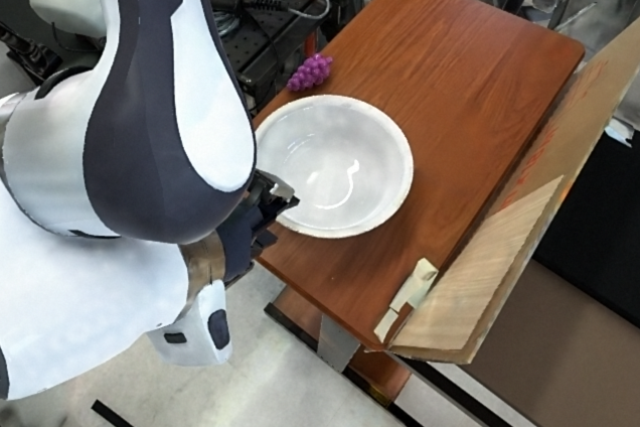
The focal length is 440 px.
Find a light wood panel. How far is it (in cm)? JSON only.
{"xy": [468, 282], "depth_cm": 45.6}
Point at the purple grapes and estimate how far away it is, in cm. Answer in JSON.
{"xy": [309, 72], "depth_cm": 67.7}
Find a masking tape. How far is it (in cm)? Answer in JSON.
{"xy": [416, 294], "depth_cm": 53.7}
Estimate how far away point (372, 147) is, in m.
0.607
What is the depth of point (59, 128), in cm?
21.1
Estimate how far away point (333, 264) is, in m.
0.566
